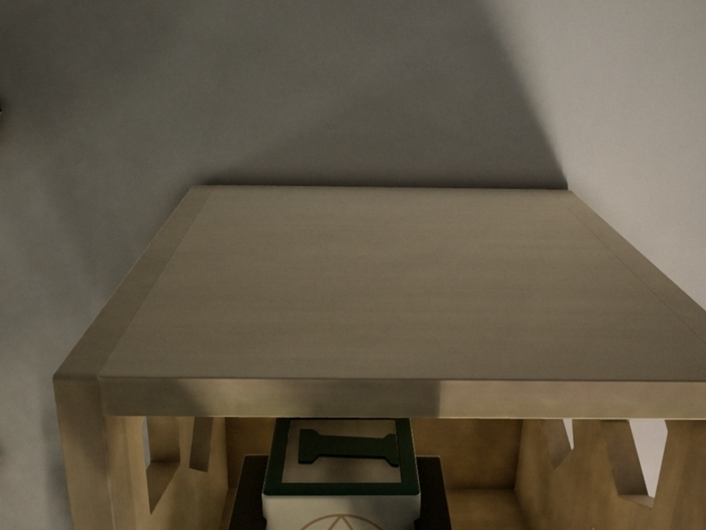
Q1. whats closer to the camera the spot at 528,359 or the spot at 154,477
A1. The spot at 528,359

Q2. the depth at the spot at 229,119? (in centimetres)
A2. About 26.1 cm

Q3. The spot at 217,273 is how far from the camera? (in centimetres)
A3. About 18.6 cm

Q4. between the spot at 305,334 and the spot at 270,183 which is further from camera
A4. The spot at 270,183

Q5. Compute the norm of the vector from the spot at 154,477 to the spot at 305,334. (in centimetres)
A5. About 7.7 cm

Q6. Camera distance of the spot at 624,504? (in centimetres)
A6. About 19.4 cm

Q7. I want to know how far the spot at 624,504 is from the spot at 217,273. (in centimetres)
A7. About 12.3 cm

